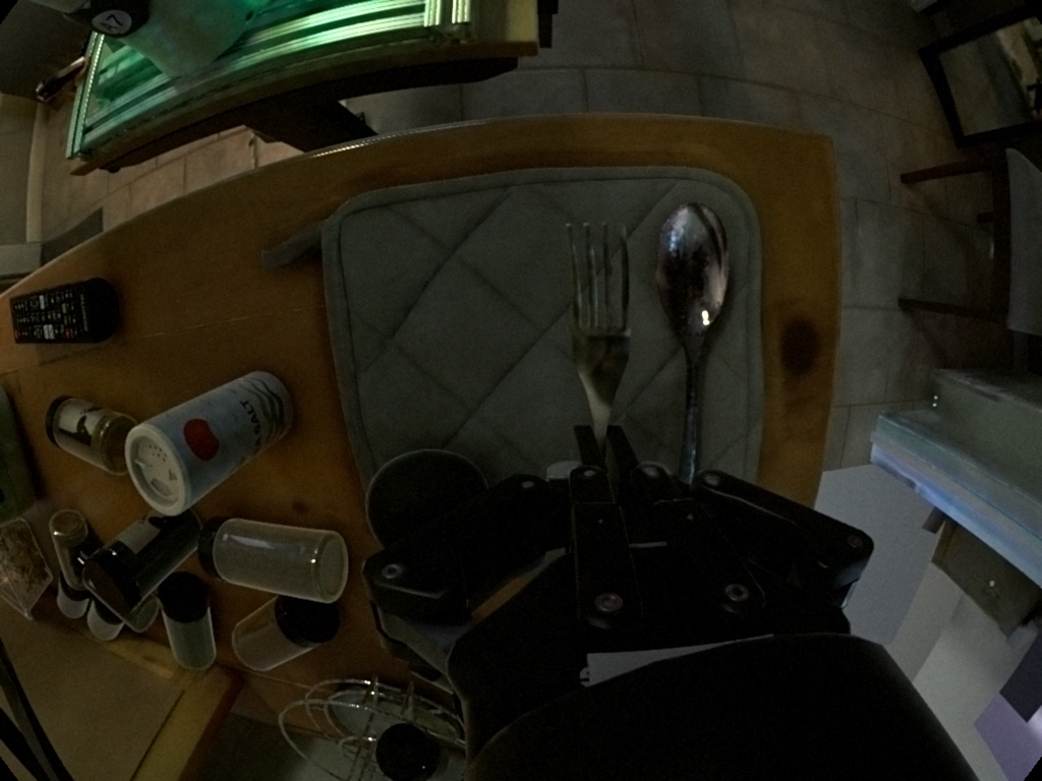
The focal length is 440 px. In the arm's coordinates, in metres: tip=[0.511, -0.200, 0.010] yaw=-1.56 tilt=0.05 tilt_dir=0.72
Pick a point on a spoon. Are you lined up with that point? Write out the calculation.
Spoon: pixel (681, 277)
Where the gripper would land: (586, 421)
Offset right in the image ≈ 0.040 m
Offset up in the image ≈ 0.070 m
Image right, in the arm's axes = (cos(yaw), sin(yaw)) = (cos(-1.56), sin(-1.56)) = (0.011, -1.000)
Image up, in the arm's axes = (-sin(yaw), cos(yaw)) = (1.000, 0.011)
Move = offset right × image right + offset up × image up = 0.040 × (0.011, -1.000) + 0.070 × (1.000, 0.011) = (0.070, -0.039) m
Goal = tip + move = (0.511, -0.200) + (0.070, -0.039) = (0.581, -0.239) m
Distance to move = √(0.070² + (-0.039)²) = 0.080 m
Lined up (within 0.02 m)? 0.080 ≥ 0.02, so no
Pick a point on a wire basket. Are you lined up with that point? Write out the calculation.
Wire basket: pixel (381, 706)
Where the gripper would land: (586, 421)
Offset right in the image ≈ -0.141 m
Offset up in the image ≈ -0.253 m
Image right, in the arm's axes = (cos(yaw), sin(yaw)) = (cos(-1.56), sin(-1.56)) = (0.011, -1.000)
Image up, in the arm's axes = (-sin(yaw), cos(yaw)) = (1.000, 0.011)
Move = offset right × image right + offset up × image up = -0.141 × (0.011, -1.000) + (-0.253) × (1.000, 0.011) = (-0.255, 0.138) m
Goal = tip + move = (0.511, -0.200) + (-0.255, 0.138) = (0.256, -0.062) m
Distance to move = √((-0.255)² + 0.138²) = 0.290 m
Lined up (within 0.02 m)? 0.290 ≥ 0.02, so no
